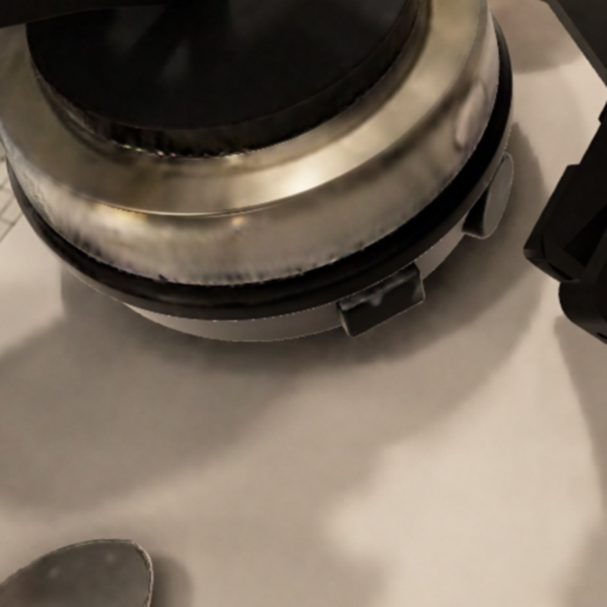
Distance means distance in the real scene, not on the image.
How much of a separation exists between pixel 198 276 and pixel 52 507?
74mm

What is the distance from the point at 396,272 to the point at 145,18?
0.085 meters

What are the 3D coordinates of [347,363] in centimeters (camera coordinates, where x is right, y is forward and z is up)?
(1.2, 30.7, -1.6)

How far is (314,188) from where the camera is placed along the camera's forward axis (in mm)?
256

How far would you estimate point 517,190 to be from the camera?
0.327m

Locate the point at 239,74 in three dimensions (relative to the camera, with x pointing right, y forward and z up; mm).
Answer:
(-14, 262, 52)

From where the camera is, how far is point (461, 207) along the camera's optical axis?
0.925 ft

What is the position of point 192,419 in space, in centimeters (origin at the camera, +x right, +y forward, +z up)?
(-2.8, 30.7, -3.0)

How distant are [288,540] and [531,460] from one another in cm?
6.1

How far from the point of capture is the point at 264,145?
0.261 m

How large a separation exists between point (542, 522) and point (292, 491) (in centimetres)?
6.1

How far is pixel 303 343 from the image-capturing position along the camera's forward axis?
313mm

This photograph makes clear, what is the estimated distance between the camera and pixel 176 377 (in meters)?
0.315

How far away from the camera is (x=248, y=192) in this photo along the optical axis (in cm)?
25.8

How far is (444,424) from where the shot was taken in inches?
11.52

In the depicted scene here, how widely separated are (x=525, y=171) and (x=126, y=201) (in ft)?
0.404

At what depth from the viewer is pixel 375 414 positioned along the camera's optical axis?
29.8 centimetres
